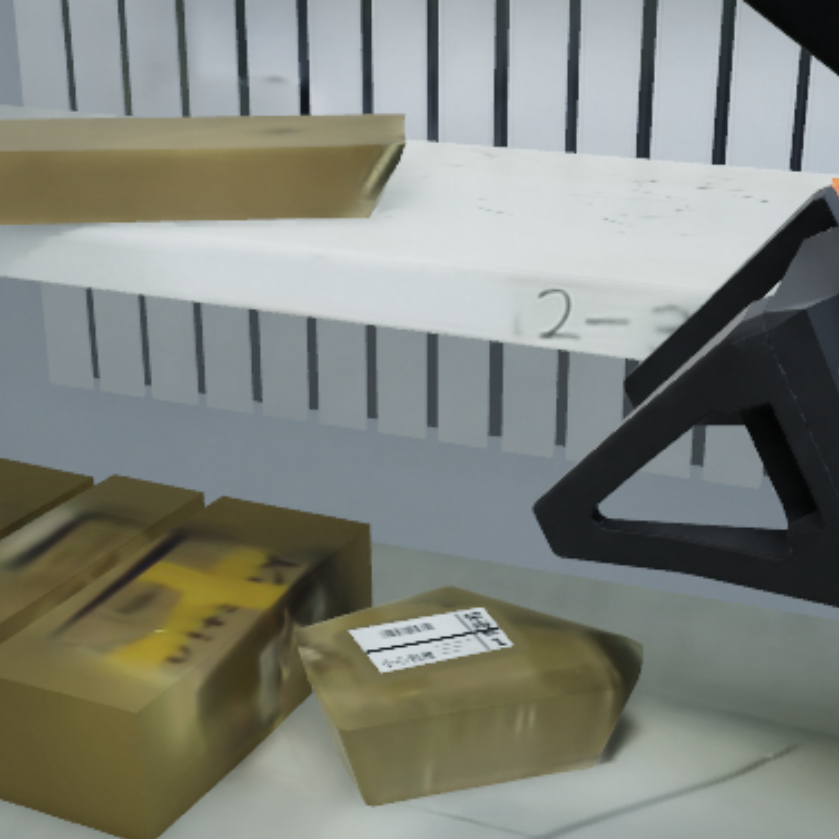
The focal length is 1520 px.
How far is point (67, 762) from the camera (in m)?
1.27
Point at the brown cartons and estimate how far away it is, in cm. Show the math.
Location: (194, 599)
Opposite edges: (114, 567), (242, 758)
Span in pixels = √((242 - 114)² + (758 - 567)²) = 230 px
Actual span ≈ 22.2 cm
Distance = focal length × actual span / span in pixels = 1520 × 22.2 / 230 = 146.7 cm
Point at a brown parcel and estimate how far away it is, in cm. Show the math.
Location: (439, 657)
Opposite edges: (322, 712), (643, 655)
Span in pixels = √((643 - 322)² + (712 - 655)²) = 326 px
Actual span ≈ 29.2 cm
Distance = focal length × actual span / span in pixels = 1520 × 29.2 / 326 = 136.1 cm
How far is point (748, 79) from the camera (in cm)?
135.9
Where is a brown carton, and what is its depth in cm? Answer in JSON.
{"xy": [272, 163], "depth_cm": 119.8}
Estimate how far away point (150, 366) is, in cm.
173.1
